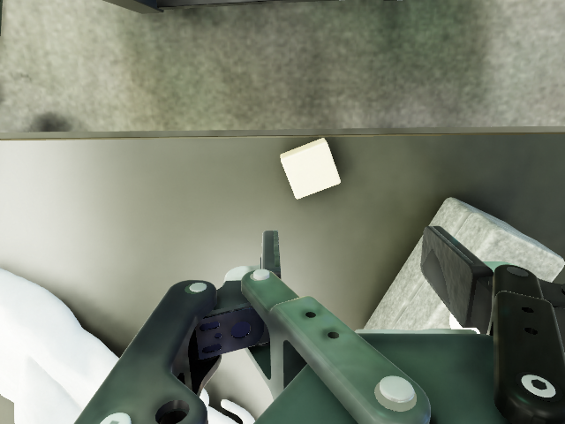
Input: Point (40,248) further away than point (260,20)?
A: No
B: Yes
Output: A
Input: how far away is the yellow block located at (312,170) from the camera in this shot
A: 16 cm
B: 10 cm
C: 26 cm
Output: C
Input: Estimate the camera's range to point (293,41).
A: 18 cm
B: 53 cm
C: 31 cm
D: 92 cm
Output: D
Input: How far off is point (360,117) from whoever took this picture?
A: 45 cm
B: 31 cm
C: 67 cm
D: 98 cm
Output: D
